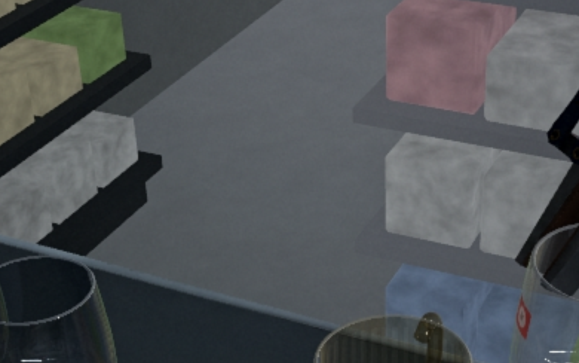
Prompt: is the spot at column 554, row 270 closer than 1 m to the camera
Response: Yes

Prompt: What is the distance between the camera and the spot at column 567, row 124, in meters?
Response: 0.596 m

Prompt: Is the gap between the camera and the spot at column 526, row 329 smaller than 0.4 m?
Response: No

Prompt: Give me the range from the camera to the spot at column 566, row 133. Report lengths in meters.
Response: 0.596 m

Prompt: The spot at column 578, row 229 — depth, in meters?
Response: 0.581 m

